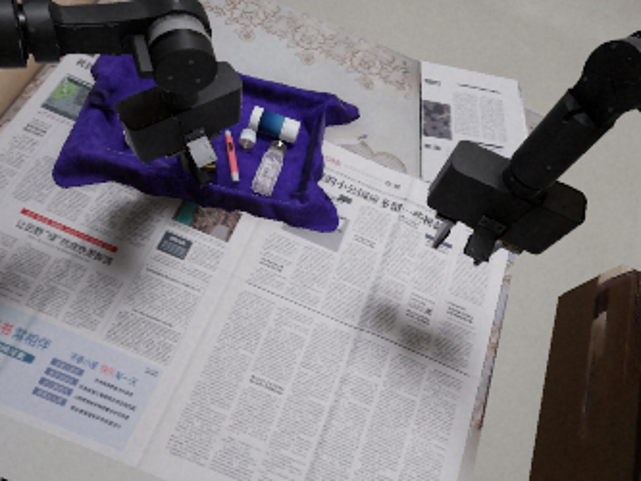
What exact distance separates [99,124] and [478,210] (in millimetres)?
563

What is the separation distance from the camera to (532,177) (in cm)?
48.5

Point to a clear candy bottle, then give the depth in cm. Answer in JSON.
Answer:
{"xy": [270, 156], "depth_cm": 80.1}

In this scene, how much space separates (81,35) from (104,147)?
0.365 m

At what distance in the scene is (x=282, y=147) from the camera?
0.817 metres

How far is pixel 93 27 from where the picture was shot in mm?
428

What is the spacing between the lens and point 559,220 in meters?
0.518

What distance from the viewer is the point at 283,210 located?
78.1 centimetres

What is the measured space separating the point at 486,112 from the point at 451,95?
0.237 feet

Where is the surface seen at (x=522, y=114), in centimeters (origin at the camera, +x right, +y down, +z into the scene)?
(38.5, -24.0, 98.4)

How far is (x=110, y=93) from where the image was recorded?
2.649 ft

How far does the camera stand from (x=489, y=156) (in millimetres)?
532

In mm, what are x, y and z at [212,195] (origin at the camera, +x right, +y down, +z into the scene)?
(-158, -67, 768)

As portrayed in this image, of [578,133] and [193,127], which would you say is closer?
[578,133]

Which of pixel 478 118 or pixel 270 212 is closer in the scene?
pixel 270 212

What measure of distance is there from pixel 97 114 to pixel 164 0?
1.276 ft

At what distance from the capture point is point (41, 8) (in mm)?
407

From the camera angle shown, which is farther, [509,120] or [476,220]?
[509,120]
